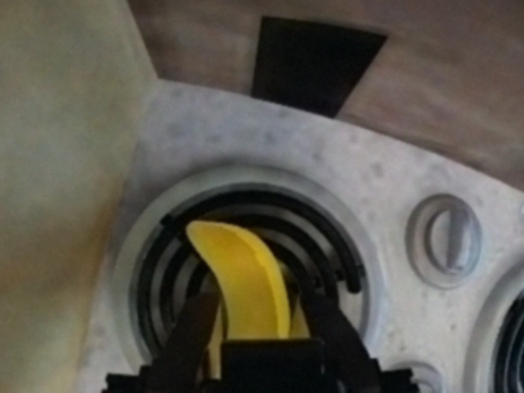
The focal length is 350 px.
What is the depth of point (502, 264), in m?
0.173
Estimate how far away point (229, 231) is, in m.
0.134
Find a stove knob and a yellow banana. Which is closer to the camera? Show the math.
Stove knob: at (449, 231), depth ≈ 16.2 cm
Yellow banana: at (264, 295), depth ≈ 12.6 cm
Compare the depths: 12.6 < 16.2
Answer: yellow banana
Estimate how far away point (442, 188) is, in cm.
17.5
